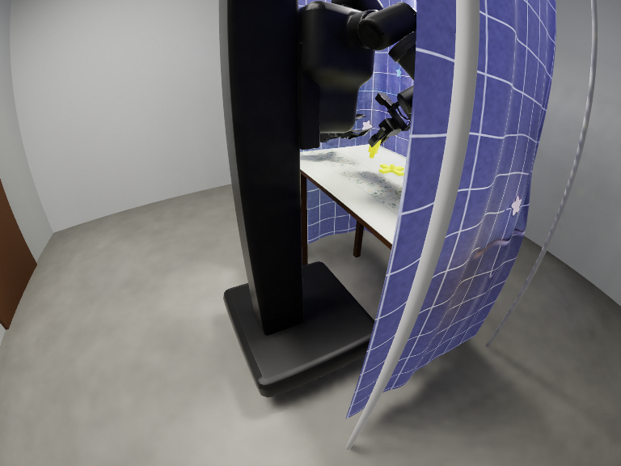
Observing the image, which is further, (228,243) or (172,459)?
(228,243)

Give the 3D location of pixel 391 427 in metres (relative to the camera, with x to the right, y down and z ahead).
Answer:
(0.326, 0.780, 0.858)

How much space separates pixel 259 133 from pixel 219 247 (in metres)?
1.432

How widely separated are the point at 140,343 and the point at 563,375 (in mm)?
2308

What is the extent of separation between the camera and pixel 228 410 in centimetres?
92.6

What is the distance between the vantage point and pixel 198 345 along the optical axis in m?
1.204

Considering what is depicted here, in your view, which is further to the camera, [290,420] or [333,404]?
[333,404]

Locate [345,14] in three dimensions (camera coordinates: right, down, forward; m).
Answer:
(0.087, -0.539, 0.512)

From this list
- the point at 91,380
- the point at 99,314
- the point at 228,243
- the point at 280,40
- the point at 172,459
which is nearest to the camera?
the point at 280,40

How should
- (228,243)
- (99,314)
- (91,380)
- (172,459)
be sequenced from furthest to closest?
(228,243) → (99,314) → (91,380) → (172,459)

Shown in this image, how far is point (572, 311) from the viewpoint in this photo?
1.212 meters

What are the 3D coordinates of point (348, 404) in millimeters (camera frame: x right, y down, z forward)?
(160, 712, 966)

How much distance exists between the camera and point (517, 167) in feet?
1.774

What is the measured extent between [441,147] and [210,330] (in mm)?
1340

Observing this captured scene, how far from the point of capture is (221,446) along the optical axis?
78.6 cm

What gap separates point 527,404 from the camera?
80.5cm

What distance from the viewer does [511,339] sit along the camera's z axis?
1.143 metres

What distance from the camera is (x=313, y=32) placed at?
519mm

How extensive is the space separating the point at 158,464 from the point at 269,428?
0.502 metres

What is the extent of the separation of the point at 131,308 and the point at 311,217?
4.148 ft

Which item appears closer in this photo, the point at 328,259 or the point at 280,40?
the point at 280,40

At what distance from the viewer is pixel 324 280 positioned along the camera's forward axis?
131.9 centimetres

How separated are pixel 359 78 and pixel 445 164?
1.717ft
